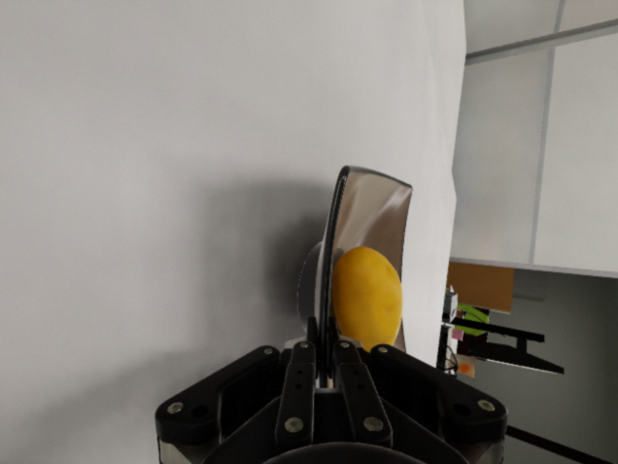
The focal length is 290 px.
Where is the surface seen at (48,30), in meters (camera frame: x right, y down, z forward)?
(-0.101, -0.078, 0.111)

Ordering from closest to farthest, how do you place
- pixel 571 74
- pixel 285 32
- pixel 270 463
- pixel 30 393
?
pixel 270 463 → pixel 30 393 → pixel 285 32 → pixel 571 74

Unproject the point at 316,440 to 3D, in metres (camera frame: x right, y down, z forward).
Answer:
(0.002, 0.068, 0.094)

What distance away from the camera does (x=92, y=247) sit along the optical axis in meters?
0.128

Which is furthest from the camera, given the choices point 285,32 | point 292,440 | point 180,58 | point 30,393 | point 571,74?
point 571,74

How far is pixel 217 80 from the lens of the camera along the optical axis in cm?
17.7

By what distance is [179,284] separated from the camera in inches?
6.46

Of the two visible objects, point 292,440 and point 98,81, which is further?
point 98,81

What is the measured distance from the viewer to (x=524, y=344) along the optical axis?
4.018 feet

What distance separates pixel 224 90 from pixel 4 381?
0.570 ft

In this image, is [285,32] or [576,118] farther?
[576,118]

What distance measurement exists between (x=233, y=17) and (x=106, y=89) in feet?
0.334

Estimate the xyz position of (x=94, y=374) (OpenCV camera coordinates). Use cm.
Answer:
(-9.8, 6.5, 13.2)

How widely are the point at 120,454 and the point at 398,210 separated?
0.296 metres

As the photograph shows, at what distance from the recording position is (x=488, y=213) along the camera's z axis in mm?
1423

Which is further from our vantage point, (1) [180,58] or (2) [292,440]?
(1) [180,58]

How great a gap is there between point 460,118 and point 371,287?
59.38 inches

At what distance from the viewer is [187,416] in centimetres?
10.0

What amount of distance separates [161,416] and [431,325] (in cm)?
93.1

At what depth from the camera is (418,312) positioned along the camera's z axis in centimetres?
71.4

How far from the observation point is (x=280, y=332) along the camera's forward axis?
24.7cm

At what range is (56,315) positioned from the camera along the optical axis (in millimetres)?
119

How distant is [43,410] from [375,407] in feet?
0.435
